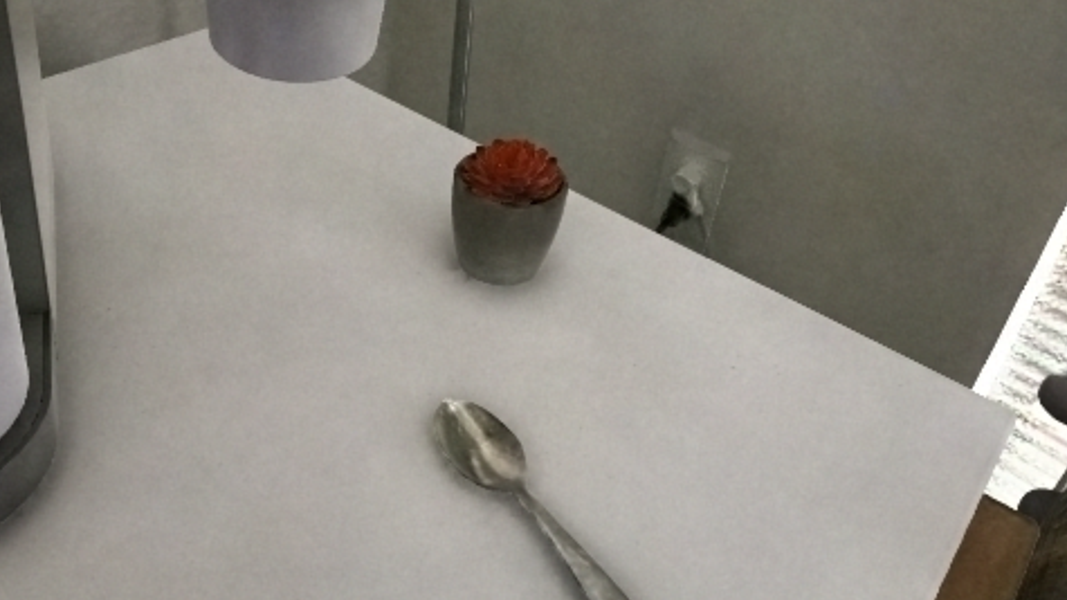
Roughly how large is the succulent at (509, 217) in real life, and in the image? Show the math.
Real size ≈ 7.7 cm
Edges: (509, 142), (509, 285)
Size in the image = 285 - 142 = 143 px
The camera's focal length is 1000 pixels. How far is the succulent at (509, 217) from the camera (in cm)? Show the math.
Depth = focal length × real size / size in the image = 1000 × 7.7 / 143 = 53.8 cm
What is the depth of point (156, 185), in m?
0.58
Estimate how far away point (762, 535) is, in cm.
41.6
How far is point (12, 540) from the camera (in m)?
0.37
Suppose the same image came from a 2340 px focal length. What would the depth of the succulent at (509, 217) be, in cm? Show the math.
Depth = focal length × real size / size in the image = 2340 × 7.7 / 143 = 126.0 cm
